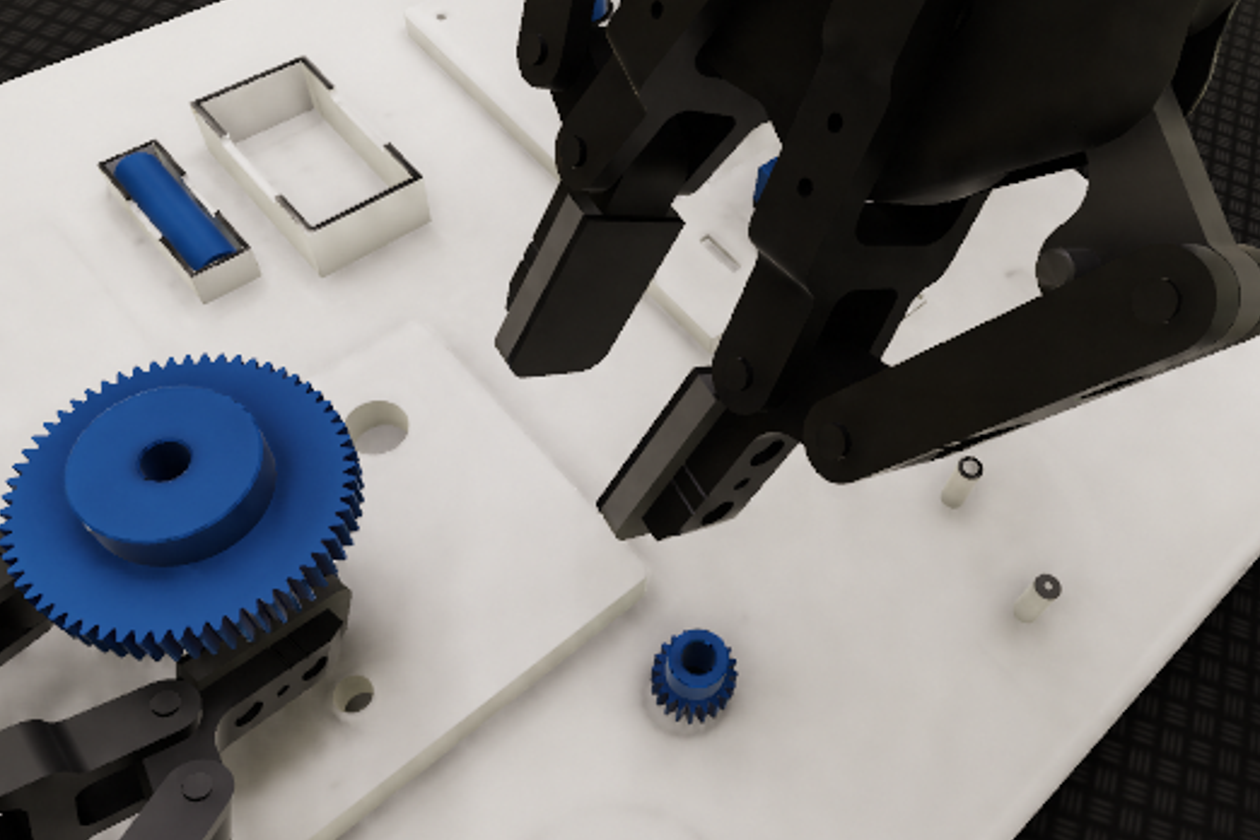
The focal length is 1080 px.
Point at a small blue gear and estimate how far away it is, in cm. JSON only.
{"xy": [669, 672], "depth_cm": 26.8}
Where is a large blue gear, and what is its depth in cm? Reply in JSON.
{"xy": [167, 457], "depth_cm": 20.5}
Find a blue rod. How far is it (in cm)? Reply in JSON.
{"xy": [141, 179], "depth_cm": 32.7}
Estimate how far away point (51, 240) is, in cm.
32.7
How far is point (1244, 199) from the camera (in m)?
0.427
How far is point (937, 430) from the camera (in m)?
0.135
